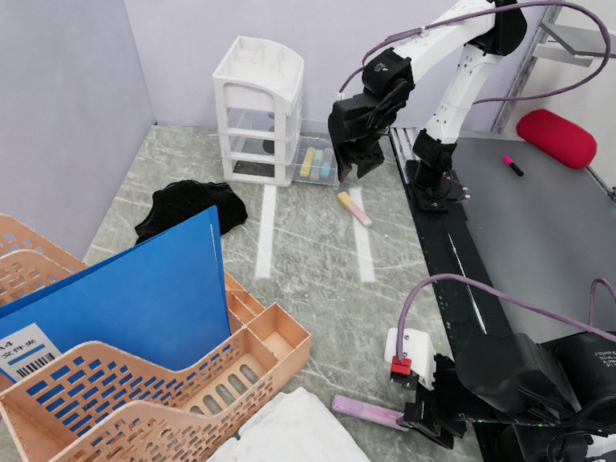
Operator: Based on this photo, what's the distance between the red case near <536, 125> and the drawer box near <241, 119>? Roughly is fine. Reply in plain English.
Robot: I get 88 cm.
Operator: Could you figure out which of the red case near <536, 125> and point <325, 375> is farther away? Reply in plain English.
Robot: The red case near <536, 125> is farther.
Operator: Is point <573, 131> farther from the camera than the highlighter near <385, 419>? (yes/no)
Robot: yes
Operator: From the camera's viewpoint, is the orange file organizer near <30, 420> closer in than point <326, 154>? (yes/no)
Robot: yes
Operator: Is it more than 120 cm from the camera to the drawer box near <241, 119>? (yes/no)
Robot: no
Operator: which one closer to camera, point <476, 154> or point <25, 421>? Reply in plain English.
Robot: That's point <25, 421>.
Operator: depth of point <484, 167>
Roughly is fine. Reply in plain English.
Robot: The camera is 108 cm from point <484, 167>.
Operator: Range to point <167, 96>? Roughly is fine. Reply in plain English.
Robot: It's 113 cm away.
